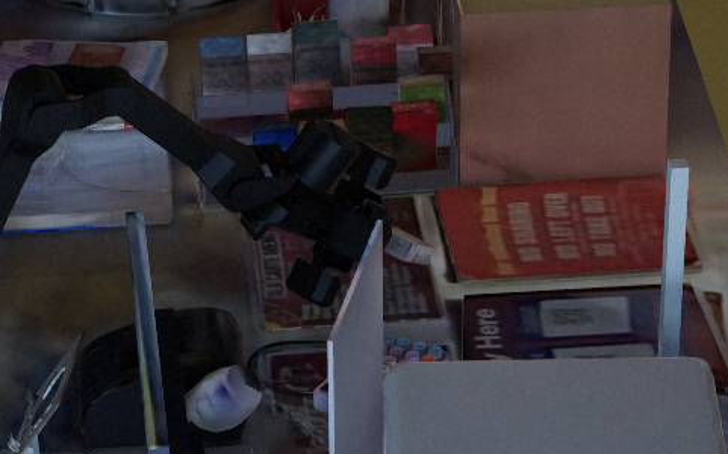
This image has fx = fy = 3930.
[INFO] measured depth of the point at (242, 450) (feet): 14.0
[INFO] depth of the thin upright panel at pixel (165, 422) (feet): 12.2
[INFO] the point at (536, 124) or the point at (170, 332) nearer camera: point at (170, 332)
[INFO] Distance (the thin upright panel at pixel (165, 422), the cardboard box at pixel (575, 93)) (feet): 3.6
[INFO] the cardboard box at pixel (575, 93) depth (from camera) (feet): 15.4
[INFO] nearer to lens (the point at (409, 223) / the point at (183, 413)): point at (183, 413)
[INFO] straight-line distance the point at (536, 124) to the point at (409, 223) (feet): 0.6
